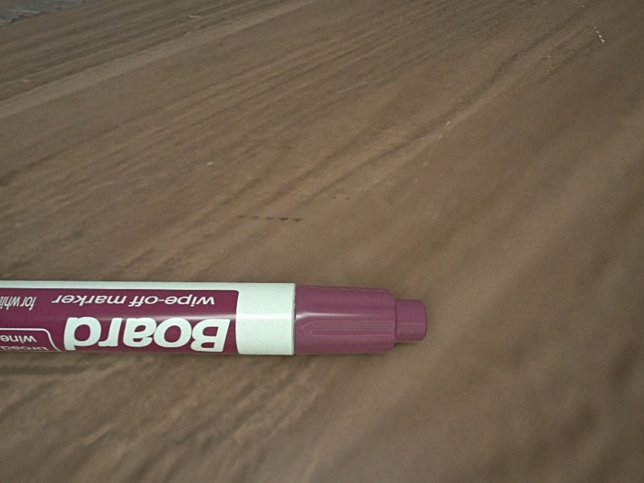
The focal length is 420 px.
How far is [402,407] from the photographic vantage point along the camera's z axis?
0.100 m

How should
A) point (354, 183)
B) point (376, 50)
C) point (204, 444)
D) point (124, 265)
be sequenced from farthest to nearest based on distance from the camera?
1. point (376, 50)
2. point (354, 183)
3. point (124, 265)
4. point (204, 444)

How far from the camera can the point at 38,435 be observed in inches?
3.73

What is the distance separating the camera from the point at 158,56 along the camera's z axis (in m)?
0.194

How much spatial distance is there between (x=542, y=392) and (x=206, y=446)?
0.264ft

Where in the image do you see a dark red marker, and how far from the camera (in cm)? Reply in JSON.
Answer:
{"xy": [10, 309], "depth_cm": 9.5}

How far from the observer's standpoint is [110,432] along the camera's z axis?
0.096 metres

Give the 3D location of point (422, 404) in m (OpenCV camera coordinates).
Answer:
(0.024, 0.039, 0.100)

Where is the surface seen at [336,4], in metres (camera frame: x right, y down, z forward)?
(0.008, -0.129, 0.230)

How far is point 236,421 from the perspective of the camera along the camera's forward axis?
9.7 centimetres

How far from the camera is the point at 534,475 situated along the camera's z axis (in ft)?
0.300

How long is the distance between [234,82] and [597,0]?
213 millimetres

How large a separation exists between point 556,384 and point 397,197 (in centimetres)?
7.1

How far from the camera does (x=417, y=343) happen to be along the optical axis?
0.110 m

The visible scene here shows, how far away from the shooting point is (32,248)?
126 millimetres

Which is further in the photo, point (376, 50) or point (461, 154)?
point (376, 50)

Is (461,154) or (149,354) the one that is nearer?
(149,354)

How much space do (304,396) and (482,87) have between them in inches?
5.97
